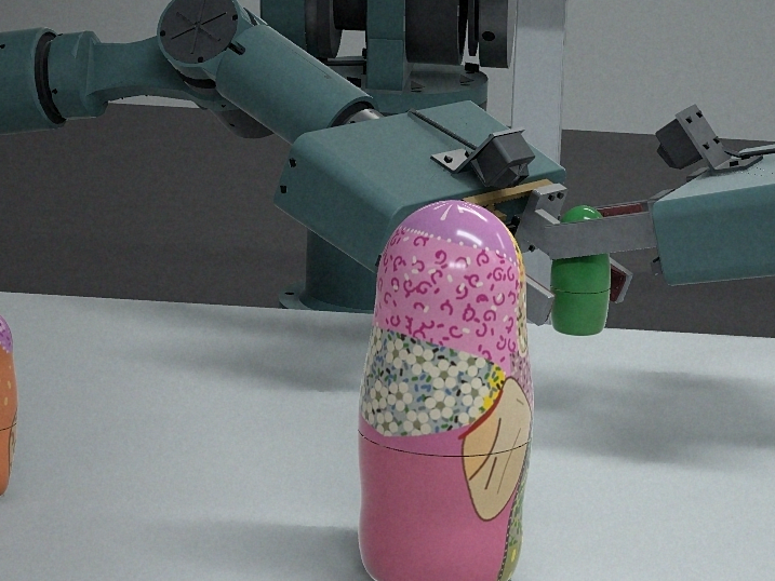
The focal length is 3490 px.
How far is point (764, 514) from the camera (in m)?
1.691
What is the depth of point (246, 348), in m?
1.931
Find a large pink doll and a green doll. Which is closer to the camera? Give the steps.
Large pink doll: pixel (448, 509), depth ≈ 153.8 cm
Green doll: pixel (572, 314), depth ≈ 181.3 cm
Compare the depths: 153.8 < 181.3
Answer: large pink doll
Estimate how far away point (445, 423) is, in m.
1.527
